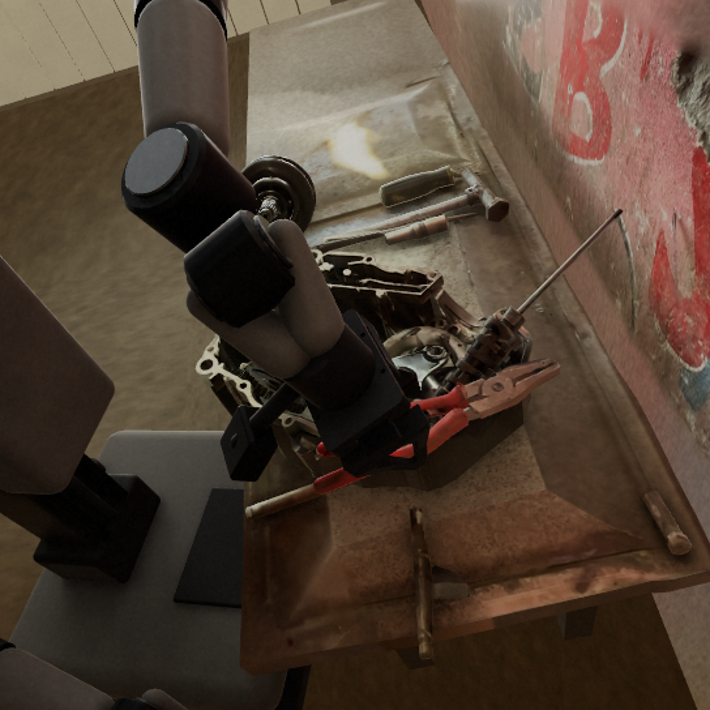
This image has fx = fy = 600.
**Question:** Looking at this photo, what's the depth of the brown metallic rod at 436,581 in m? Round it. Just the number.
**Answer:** 0.50

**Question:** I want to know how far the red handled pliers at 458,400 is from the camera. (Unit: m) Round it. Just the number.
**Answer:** 0.51

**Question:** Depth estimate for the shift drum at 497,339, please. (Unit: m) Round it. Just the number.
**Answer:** 0.53

